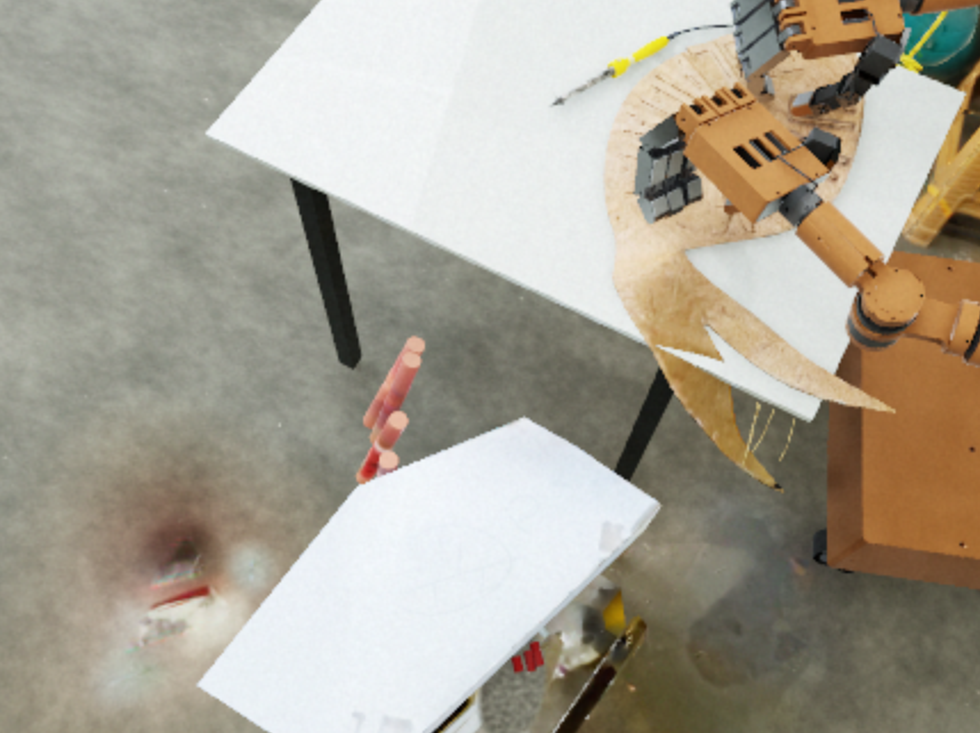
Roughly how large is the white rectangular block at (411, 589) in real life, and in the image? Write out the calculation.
True span ≈ 52.7 cm
Edge pixels: (265, 728), (568, 441)
Apparent span = √((568 - 265)² + (728 - 441)²) = 417 px
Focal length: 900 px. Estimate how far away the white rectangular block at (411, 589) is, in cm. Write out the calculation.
Distance = focal length · true span / apparent span = 900 · 52.7 / 417 = 113.7 cm
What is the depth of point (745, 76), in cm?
119.3
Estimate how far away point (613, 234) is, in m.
1.20
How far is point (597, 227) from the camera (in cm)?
120.7
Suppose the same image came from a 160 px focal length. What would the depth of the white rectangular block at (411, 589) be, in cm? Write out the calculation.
Distance = focal length · true span / apparent span = 160 · 52.7 / 417 = 20.2 cm
